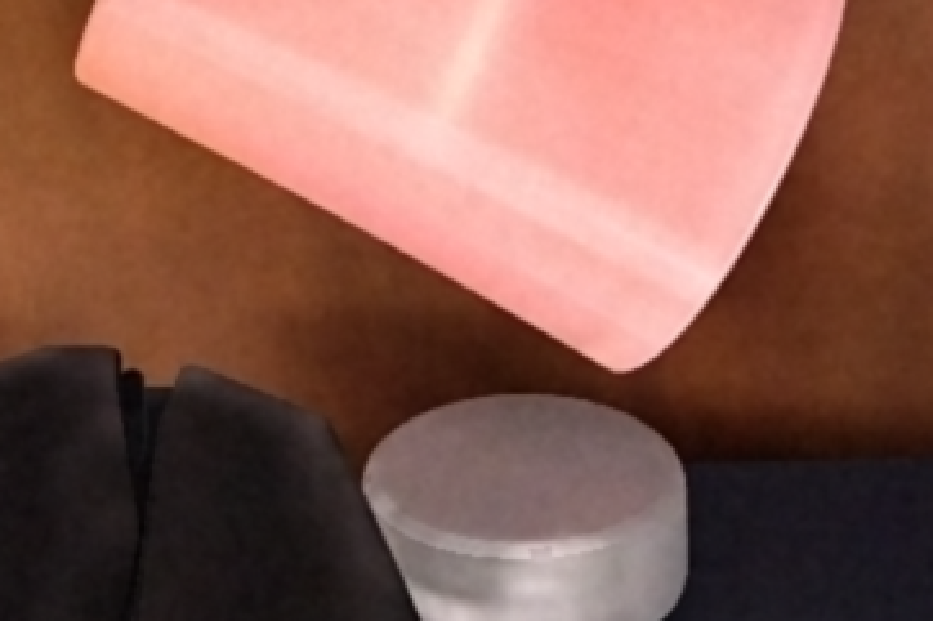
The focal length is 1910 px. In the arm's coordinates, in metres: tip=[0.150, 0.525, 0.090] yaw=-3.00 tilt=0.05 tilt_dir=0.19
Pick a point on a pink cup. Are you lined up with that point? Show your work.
Pink cup: at (565, 81)
Where the gripper would land: (197, 112)
Gap right in the picture ~ 0.028 m
Gap up in the picture ~ 0.006 m
Picture right, in the arm's axes = (cos(yaw), sin(yaw)) = (cos(-3.00), sin(-3.00)) = (-0.990, -0.141)
Picture up, in the arm's axes = (-sin(yaw), cos(yaw)) = (0.141, -0.990)
Move = gap right * picture right + gap up * picture up = 0.028 * (-0.990, -0.141) + 0.006 * (0.141, -0.990) = (-0.027, -0.010) m
Target = tip + move = (0.150, 0.525) + (-0.027, -0.010) = (0.123, 0.515) m
Length of the move = sqrt((-0.027)**2 + (-0.010)**2) = 0.029 m
Lined up (within 0.02 m)? 0.029 >= 0.02, so no
